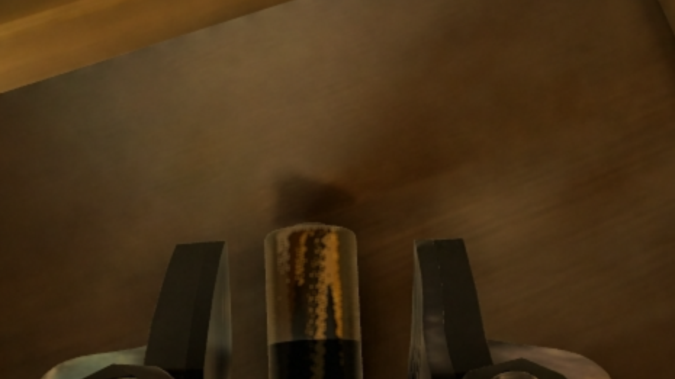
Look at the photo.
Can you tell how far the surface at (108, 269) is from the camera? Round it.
The surface at (108, 269) sits 19 cm from the camera.
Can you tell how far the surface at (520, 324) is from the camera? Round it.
The surface at (520, 324) sits 20 cm from the camera.
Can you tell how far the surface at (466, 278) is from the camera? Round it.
The surface at (466, 278) sits 15 cm from the camera.
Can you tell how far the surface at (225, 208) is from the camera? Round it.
The surface at (225, 208) sits 19 cm from the camera.
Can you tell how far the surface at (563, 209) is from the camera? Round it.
The surface at (563, 209) sits 20 cm from the camera.
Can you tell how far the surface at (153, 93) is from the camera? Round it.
The surface at (153, 93) sits 20 cm from the camera.
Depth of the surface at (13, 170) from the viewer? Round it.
In this image, the depth of the surface at (13, 170) is roughly 19 cm.
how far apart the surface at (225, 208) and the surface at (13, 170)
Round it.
Straight-line distance, the surface at (225, 208) to the surface at (13, 170): 3 cm.
